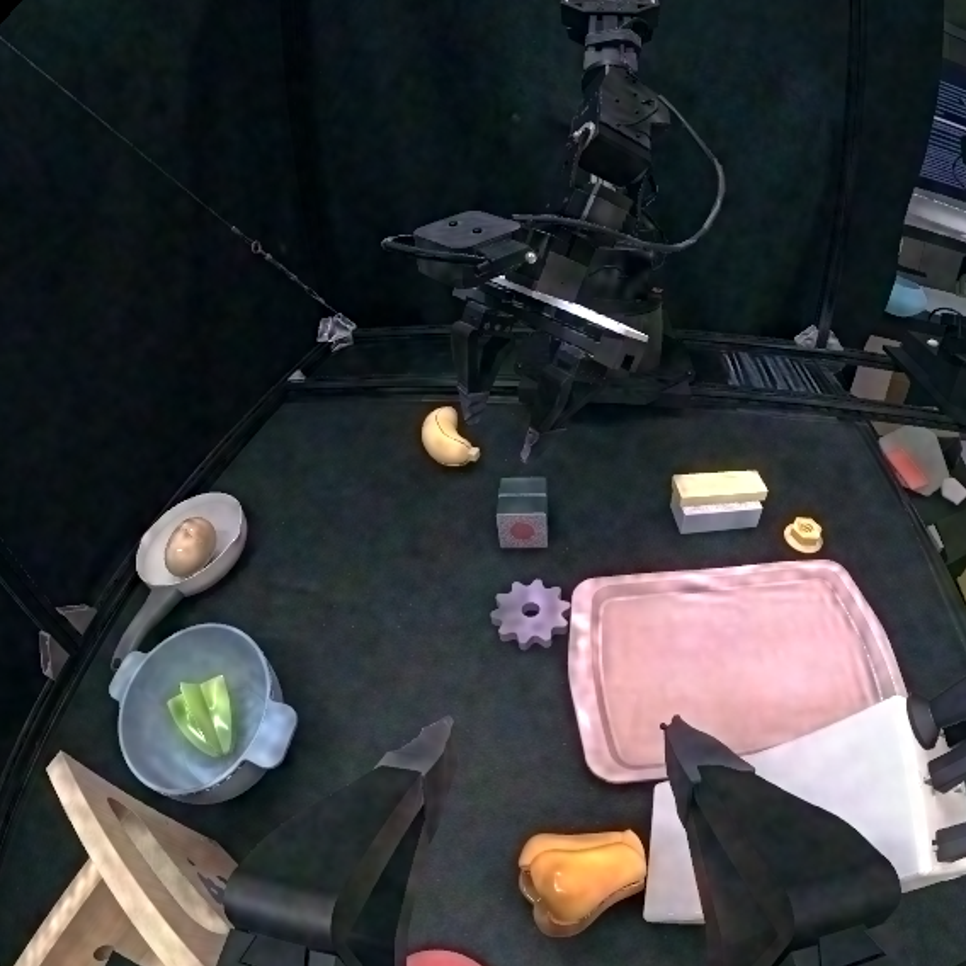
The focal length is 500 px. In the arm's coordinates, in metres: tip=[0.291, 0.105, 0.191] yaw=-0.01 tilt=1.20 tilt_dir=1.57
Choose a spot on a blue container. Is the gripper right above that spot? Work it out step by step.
Blue container: at (172, 662)
Where the gripper would land: (563, 831)
Error right in the image ≈ -0.266 m
Error up in the image ≈ 0.066 m
Image right, in the arm's axes = (cos(yaw), sin(yaw)) = (cos(-0.01), sin(-0.01)) = (1.000, -0.010)
Image up, in the arm's axes = (-sin(yaw), cos(yaw)) = (0.010, 1.000)
Move = error right × image right + error up × image up = -0.266 × (1.000, -0.010) + 0.066 × (0.010, 1.000) = (-0.265, 0.069) m
New position = tip + move = (0.291, 0.105) + (-0.265, 0.069) = (0.026, 0.174) m
Length of the move = √((-0.265)² + 0.069²) = 0.274 m
Lined up (within 0.02 m)? 0.274 ≥ 0.02, so no
